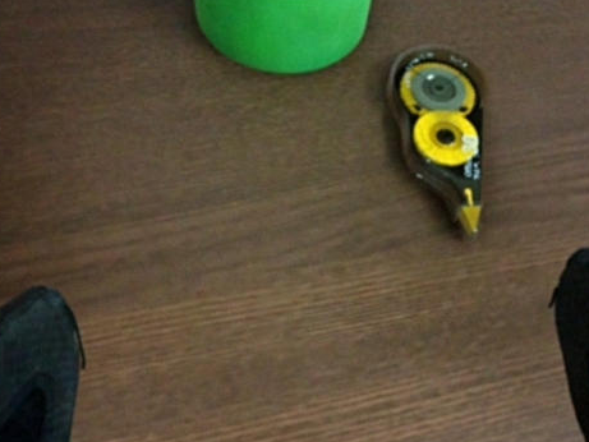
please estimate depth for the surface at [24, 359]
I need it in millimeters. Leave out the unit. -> 81
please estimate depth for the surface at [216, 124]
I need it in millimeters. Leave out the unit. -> 289
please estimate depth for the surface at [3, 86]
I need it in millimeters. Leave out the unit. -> 292
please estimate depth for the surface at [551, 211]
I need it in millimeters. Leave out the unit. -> 277
